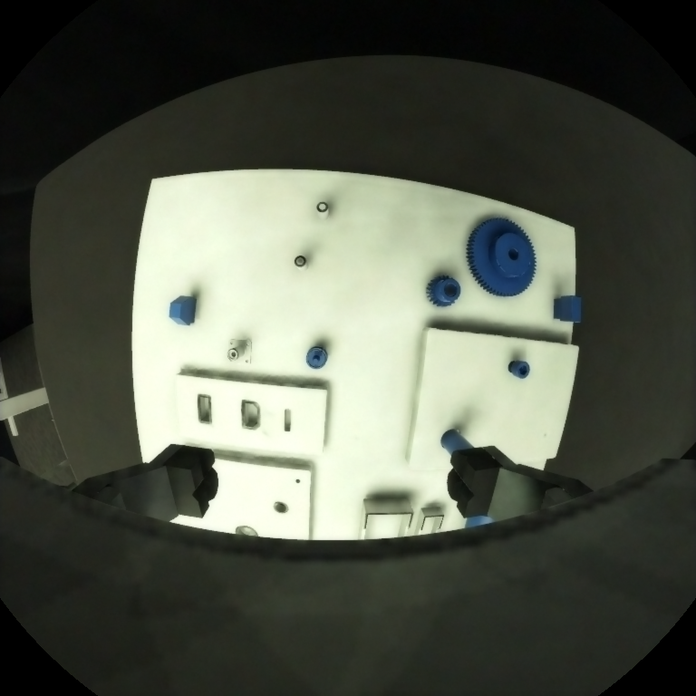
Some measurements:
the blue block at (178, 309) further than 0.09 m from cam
Yes.
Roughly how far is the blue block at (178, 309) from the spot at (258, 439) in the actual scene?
0.109 m.
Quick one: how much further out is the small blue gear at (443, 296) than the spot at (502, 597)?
0.164 m.
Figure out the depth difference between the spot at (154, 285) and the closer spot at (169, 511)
0.130 m.
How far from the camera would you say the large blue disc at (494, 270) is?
0.198 m.
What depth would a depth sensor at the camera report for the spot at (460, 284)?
0.208 m.
